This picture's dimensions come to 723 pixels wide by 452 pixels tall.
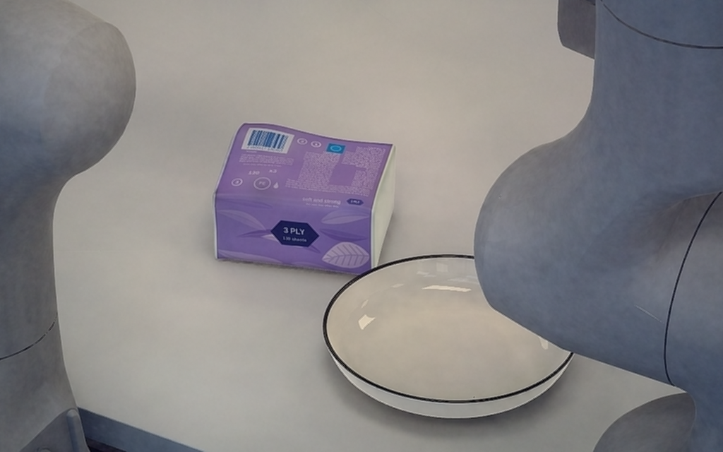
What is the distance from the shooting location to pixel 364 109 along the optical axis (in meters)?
1.89

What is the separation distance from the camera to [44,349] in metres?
1.44

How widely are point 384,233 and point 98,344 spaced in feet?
0.81

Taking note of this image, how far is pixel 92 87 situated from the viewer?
1273 mm

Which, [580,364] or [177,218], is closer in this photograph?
[580,364]

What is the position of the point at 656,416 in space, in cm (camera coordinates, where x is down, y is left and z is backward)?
(10.3, -15.9, -119.2)

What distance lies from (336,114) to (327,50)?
0.12 metres

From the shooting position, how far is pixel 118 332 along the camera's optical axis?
1.61 meters

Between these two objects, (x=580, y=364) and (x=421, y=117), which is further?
(x=421, y=117)

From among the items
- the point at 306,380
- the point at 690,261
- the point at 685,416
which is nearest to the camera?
the point at 690,261

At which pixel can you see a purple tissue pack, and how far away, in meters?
[259, 219], 1.662 meters

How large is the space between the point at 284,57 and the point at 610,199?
93.9 cm

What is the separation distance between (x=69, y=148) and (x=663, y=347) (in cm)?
38.2

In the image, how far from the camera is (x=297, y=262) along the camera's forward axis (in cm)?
167.5

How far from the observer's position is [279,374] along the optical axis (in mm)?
1567

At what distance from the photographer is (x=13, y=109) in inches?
49.87

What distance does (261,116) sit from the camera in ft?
6.17

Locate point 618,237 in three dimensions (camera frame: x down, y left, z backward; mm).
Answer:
(6, -125, -1072)
